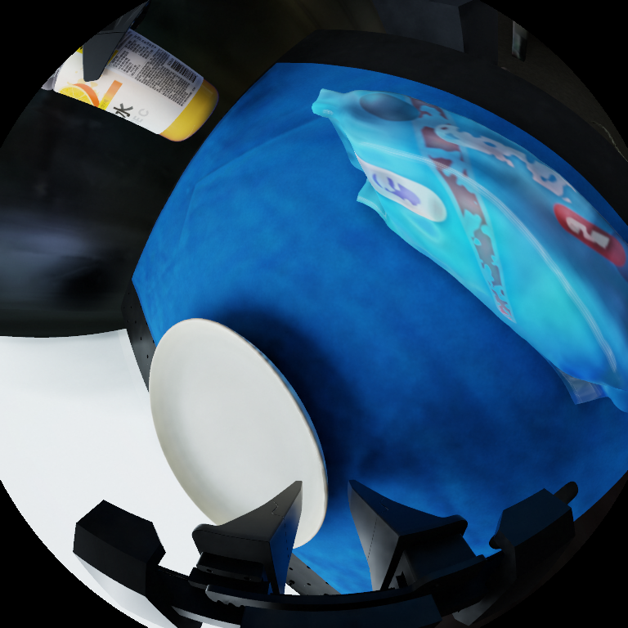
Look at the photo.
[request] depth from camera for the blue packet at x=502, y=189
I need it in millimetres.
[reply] 40 millimetres.
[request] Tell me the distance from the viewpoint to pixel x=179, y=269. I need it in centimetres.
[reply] 21.7 centimetres.
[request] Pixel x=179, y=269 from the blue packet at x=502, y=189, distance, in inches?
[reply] 9.9 inches.
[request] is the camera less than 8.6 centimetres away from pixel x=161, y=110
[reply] No.
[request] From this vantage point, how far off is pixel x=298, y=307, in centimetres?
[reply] 15.1 centimetres.
